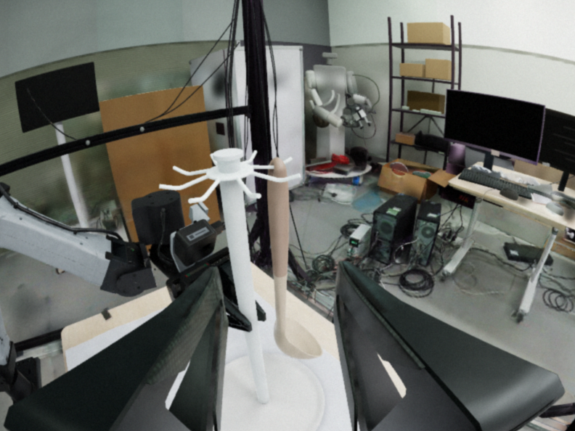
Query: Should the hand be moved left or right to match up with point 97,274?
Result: Left.
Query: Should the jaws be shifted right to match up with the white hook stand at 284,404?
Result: Yes.
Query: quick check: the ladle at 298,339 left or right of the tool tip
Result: Right.
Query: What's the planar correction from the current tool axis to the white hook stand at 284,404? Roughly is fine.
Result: 2 centimetres to the right; 41 centimetres down.
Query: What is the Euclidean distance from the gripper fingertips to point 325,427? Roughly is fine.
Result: 43 centimetres.
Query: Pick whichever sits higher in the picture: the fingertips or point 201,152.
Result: Point 201,152.
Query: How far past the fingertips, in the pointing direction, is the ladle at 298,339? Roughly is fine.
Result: 16 centimetres.
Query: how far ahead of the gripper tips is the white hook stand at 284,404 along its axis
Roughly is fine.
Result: 10 centimetres.
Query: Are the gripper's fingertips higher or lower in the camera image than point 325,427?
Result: Higher.
